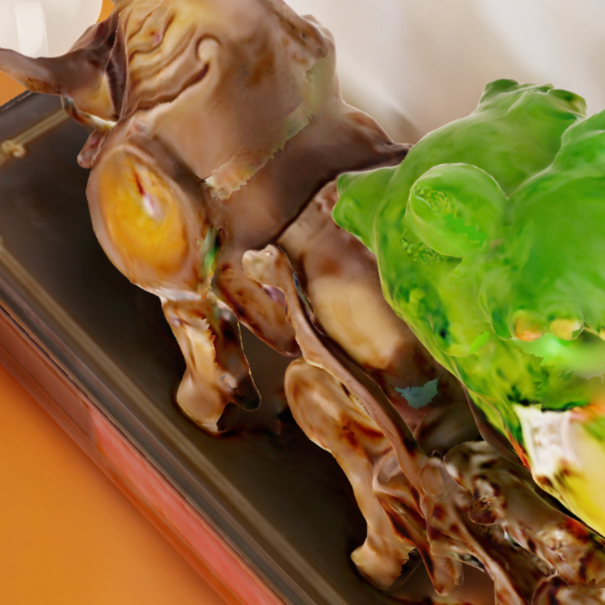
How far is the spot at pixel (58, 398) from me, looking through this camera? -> ~1010 mm
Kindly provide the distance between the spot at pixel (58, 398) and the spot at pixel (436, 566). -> ~233 mm
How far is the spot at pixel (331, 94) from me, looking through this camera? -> ~911 mm
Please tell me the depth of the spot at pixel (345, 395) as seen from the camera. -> ~881 mm
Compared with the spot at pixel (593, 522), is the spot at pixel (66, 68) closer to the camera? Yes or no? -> no
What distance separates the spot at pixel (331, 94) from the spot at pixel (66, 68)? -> ~131 mm
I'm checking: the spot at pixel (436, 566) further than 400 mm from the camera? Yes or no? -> yes
